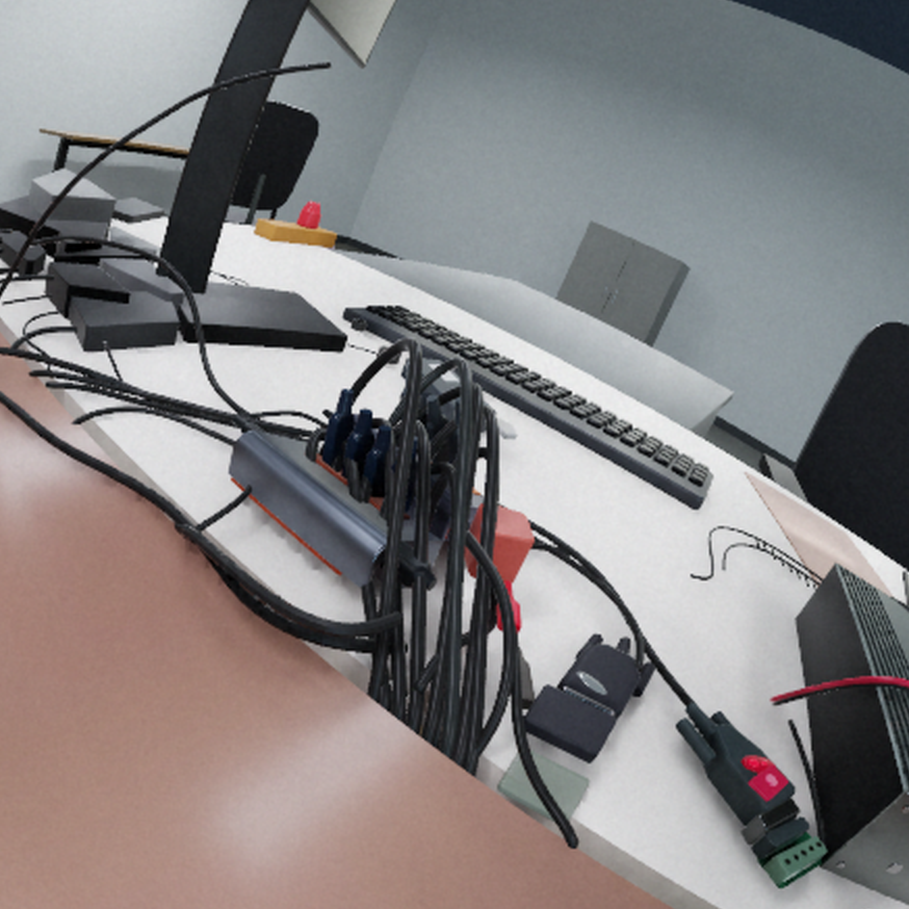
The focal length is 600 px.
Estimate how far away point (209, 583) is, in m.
0.216
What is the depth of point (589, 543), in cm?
38.8
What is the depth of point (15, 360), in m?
0.279
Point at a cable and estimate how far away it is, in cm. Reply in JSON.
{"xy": [186, 533], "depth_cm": 22.3}
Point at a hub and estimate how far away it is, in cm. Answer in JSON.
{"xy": [348, 527], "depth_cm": 23.3}
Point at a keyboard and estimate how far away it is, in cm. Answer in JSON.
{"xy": [387, 327], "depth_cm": 60.1}
